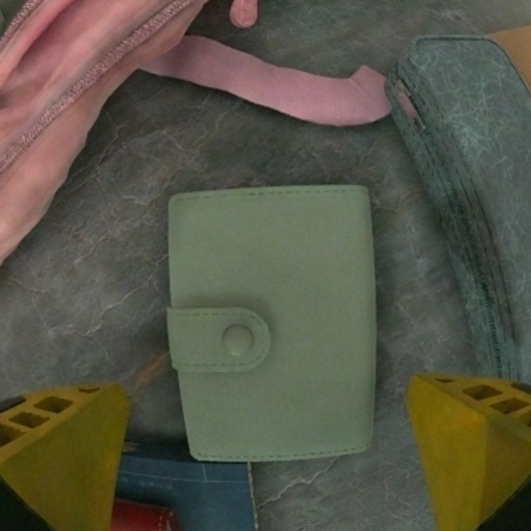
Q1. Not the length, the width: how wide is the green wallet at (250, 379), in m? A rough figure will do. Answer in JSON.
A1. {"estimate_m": 0.07}

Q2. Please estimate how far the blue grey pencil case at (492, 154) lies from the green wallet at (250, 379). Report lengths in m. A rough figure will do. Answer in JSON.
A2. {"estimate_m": 0.12}

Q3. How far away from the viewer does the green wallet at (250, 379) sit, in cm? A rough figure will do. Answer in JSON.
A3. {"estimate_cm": 10}

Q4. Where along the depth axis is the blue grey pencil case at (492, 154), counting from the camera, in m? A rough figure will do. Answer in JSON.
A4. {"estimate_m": 0.08}

